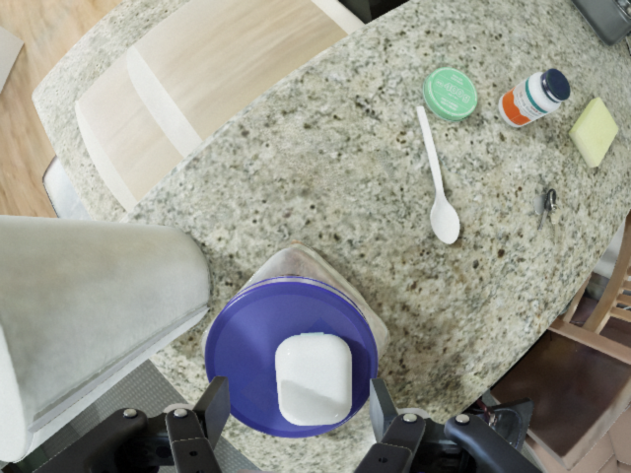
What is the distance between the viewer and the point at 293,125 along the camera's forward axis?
1.180 feet

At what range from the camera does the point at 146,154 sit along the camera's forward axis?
0.442 metres

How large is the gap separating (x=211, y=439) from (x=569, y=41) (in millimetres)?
700

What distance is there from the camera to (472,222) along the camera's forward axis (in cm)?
36.6

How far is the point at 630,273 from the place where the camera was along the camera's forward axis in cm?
60.7

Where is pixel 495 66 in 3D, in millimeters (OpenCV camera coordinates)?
(257, -243, 364)

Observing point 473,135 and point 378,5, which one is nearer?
point 473,135

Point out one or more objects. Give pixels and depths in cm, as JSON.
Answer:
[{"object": "yellow sponge", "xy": [595, 120], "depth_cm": 34.7}, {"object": "keys", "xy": [543, 200], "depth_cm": 36.4}, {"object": "bottle", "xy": [531, 98], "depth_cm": 29.1}, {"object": "white case", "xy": [325, 370], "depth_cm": 16.9}]

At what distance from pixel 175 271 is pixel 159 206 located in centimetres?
12.7

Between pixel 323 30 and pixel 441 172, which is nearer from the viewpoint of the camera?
pixel 441 172

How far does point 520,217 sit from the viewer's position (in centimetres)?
36.8

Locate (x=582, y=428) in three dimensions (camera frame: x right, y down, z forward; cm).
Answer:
(93.7, 67.4, 70.3)

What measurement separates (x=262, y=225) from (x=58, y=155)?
0.460 meters

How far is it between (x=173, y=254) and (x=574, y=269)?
53.2cm

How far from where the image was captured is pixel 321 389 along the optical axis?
169 millimetres

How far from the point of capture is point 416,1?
360 mm

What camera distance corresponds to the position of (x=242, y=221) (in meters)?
0.361

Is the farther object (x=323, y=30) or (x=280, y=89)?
(x=323, y=30)
